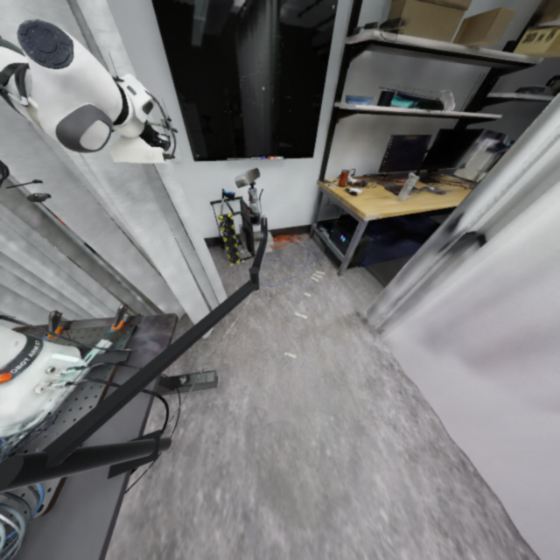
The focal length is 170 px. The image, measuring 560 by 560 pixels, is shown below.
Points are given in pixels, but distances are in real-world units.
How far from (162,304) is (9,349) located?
92.4 centimetres

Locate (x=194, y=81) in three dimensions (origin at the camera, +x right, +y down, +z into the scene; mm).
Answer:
(-612, -1422, 1188)

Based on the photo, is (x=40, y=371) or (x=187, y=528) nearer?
(x=40, y=371)

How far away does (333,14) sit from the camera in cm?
118.7

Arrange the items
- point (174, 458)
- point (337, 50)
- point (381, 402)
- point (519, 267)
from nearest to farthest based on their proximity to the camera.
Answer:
point (519, 267) < point (174, 458) < point (381, 402) < point (337, 50)

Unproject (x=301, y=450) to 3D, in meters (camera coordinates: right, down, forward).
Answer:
(0.132, 1.047, 1.019)

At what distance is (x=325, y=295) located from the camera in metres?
1.816

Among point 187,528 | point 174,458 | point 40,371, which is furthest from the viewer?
point 174,458

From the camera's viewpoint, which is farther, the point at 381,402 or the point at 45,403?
the point at 381,402

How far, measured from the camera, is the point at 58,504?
1.226 ft

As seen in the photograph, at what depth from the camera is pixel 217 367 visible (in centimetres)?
129.6

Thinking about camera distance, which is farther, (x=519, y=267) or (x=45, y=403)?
(x=519, y=267)

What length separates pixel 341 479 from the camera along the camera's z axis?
948 mm

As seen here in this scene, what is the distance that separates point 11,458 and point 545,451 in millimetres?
1648

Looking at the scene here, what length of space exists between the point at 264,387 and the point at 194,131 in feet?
6.896

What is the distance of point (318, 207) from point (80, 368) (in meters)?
2.330

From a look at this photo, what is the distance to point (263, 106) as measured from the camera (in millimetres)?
1394

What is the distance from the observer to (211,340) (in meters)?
1.427

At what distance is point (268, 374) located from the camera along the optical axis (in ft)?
4.208

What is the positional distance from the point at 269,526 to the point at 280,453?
0.260 metres

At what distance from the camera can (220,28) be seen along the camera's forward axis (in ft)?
3.529

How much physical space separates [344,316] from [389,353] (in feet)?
1.530

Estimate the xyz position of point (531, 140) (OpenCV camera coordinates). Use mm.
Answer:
(916, -508, 603)
